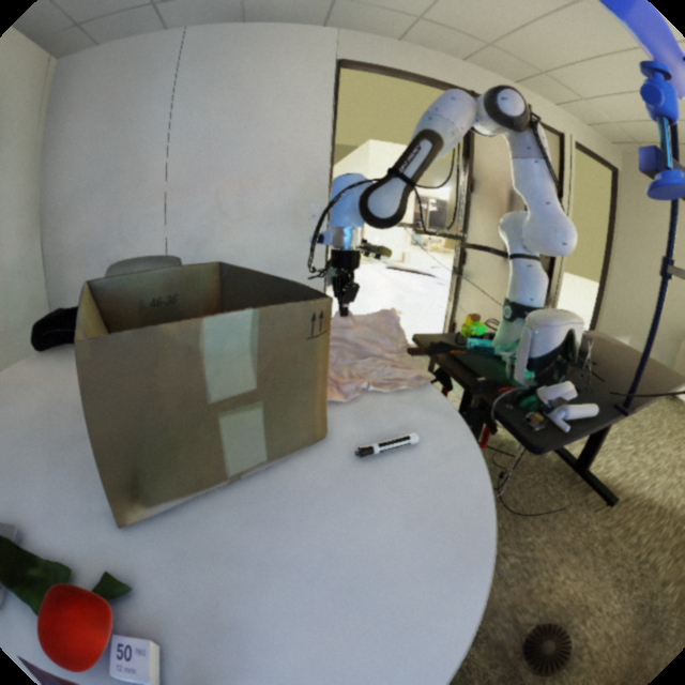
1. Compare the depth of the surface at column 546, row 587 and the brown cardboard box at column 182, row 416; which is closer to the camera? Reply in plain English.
The brown cardboard box at column 182, row 416 is in front.
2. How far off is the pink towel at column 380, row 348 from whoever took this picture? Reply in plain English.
848mm, roughly.
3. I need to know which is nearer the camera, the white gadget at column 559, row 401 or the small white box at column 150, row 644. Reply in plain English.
The small white box is closer to the camera.
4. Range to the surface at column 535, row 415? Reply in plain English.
It's about 568mm away.
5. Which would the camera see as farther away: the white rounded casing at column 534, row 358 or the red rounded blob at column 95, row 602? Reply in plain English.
The white rounded casing is deeper.
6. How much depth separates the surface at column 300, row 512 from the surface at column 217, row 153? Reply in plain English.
Roughly 1418mm farther from the camera.
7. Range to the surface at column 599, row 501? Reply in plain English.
About 1093mm.
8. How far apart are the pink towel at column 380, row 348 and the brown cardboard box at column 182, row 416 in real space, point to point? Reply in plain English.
Estimated: 588mm.
